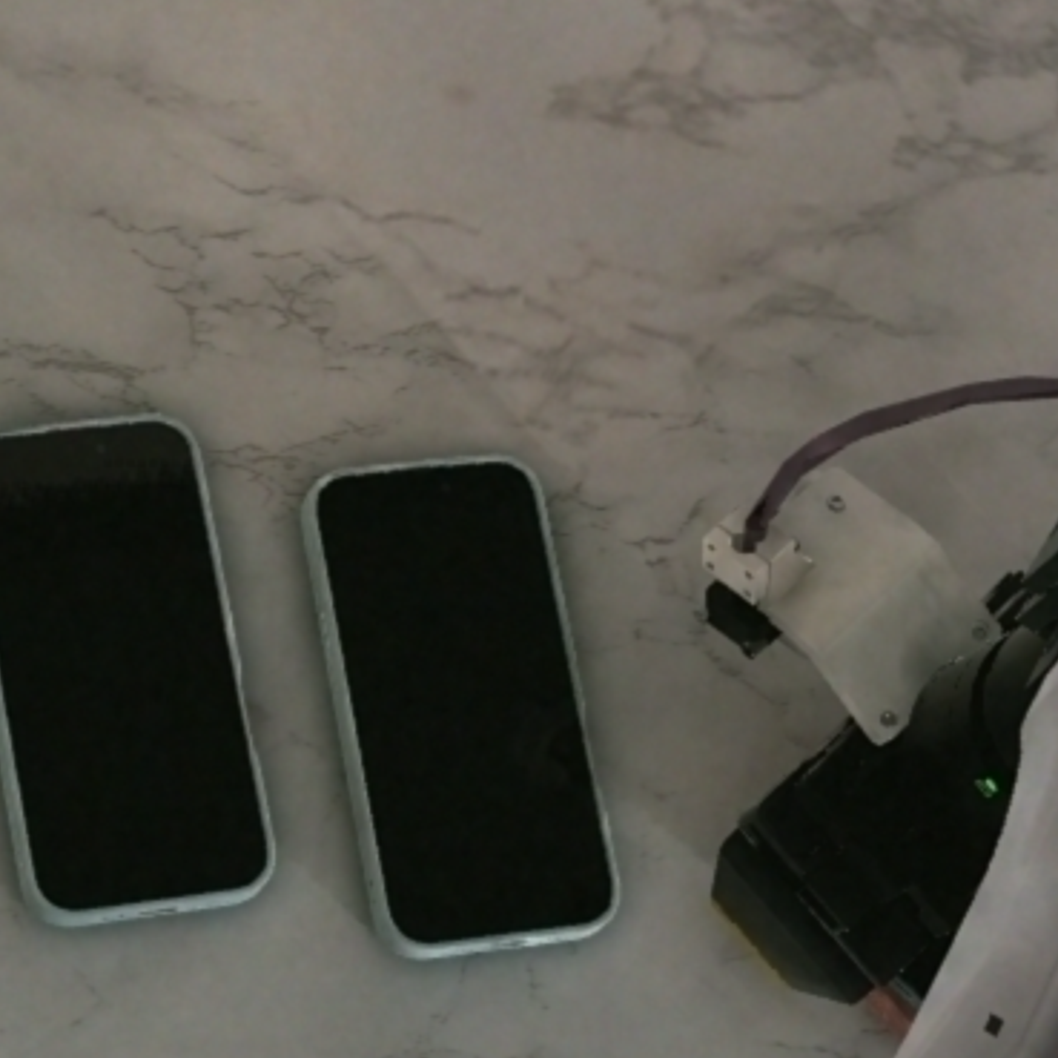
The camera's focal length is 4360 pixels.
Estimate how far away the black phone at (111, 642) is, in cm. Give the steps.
True span ≈ 14.5 cm
Opposite edges: (74, 427), (156, 900)
Span in pixels = √((156 - 74)² + (900 - 427)²) = 480 px
Distance from the camera = focal length · true span / span in pixels = 4360 · 14.5 / 480 = 131.7 cm
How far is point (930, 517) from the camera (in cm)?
137.3
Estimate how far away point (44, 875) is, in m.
1.255
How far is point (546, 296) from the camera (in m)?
1.369
